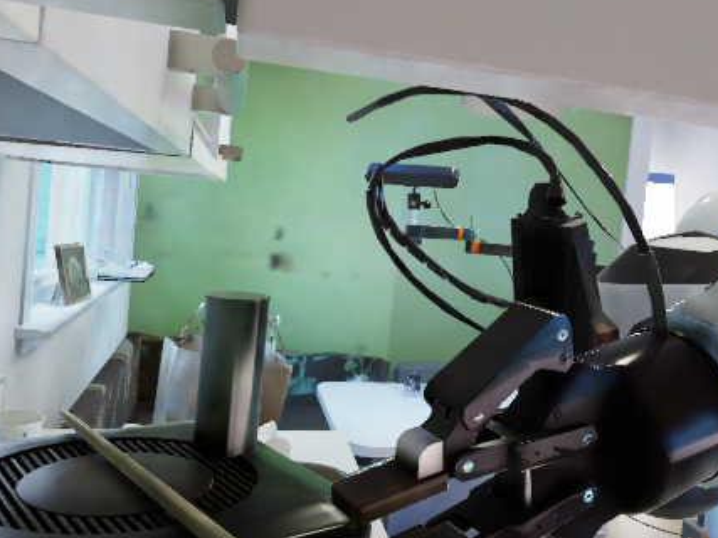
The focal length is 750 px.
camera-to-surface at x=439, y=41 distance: 3.8 inches
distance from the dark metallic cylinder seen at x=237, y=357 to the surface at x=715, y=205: 17.9 inches
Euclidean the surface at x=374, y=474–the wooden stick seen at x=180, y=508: 3.1 inches
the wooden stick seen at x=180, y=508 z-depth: 12.0 inches
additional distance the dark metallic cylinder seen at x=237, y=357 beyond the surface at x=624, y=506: 2.6 inches
